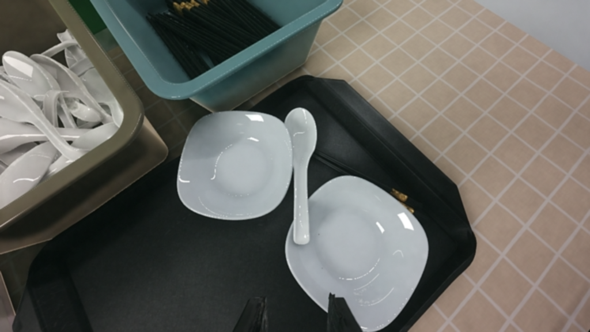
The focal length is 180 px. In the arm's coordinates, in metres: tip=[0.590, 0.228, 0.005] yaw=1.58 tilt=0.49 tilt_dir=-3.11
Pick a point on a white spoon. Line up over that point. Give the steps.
White spoon: pixel (303, 142)
Spot straight below the gripper: (297, 261)
Offset right in the image ~ 0.008 m
Offset up in the image ~ 0.133 m
Image right, in the arm's axes = (cos(yaw), sin(yaw)) = (cos(1.58), sin(1.58)) = (-0.009, 1.000)
Image up, in the arm's axes = (-sin(yaw), cos(yaw)) = (-1.000, -0.009)
Move = offset right * image right + offset up * image up = 0.008 * (-0.009, 1.000) + 0.133 * (-1.000, -0.009) = (-0.133, 0.007) m
Goal = tip + move = (0.590, 0.228) + (-0.133, 0.007) = (0.457, 0.235) m
Distance to move = sqrt((-0.133)**2 + 0.007**2) = 0.133 m
Already lined up (within 0.02 m)? 0.133 >= 0.02, so no
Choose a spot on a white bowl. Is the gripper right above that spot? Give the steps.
White bowl: pixel (243, 175)
Spot straight below the gripper: (297, 261)
Offset right in the image ~ -0.066 m
Offset up in the image ~ 0.091 m
Image right, in the arm's axes = (cos(yaw), sin(yaw)) = (cos(1.58), sin(1.58)) = (-0.009, 1.000)
Image up, in the arm's axes = (-sin(yaw), cos(yaw)) = (-1.000, -0.009)
Move = offset right * image right + offset up * image up = -0.066 * (-0.009, 1.000) + 0.091 * (-1.000, -0.009) = (-0.090, -0.067) m
Goal = tip + move = (0.590, 0.228) + (-0.090, -0.067) = (0.500, 0.161) m
Distance to move = sqrt((-0.090)**2 + (-0.067)**2) = 0.112 m
Lined up (within 0.02 m)? 0.112 >= 0.02, so no
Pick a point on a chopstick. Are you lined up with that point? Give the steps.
Chopstick: pixel (268, 26)
Spot straight below the gripper: (297, 261)
Offset right in the image ~ -0.045 m
Offset up in the image ~ 0.328 m
Image right, in the arm's axes = (cos(yaw), sin(yaw)) = (cos(1.58), sin(1.58)) = (-0.009, 1.000)
Image up, in the arm's axes = (-sin(yaw), cos(yaw)) = (-1.000, -0.009)
Move = offset right * image right + offset up * image up = -0.045 * (-0.009, 1.000) + 0.328 * (-1.000, -0.009) = (-0.328, -0.048) m
Goal = tip + move = (0.590, 0.228) + (-0.328, -0.048) = (0.262, 0.180) m
Distance to move = sqrt((-0.328)**2 + (-0.048)**2) = 0.331 m
Lined up (within 0.02 m)? 0.331 >= 0.02, so no
